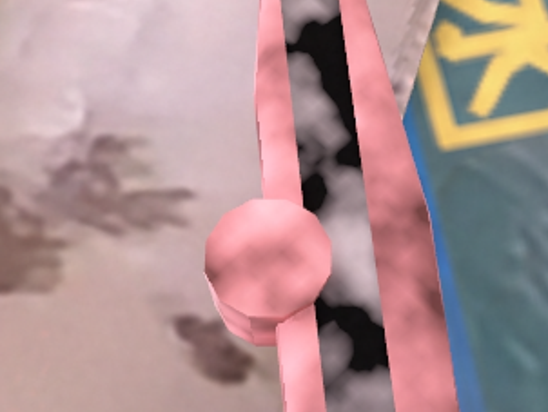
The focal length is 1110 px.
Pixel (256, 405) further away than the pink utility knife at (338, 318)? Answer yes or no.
yes

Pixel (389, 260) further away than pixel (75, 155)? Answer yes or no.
no

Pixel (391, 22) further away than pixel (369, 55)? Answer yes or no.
yes

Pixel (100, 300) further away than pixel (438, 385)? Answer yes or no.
yes

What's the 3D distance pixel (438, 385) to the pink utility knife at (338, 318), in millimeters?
about 14 mm

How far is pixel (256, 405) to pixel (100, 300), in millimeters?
about 41 mm

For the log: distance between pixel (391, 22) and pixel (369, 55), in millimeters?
about 115 mm

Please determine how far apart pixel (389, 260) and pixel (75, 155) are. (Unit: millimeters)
about 131 mm

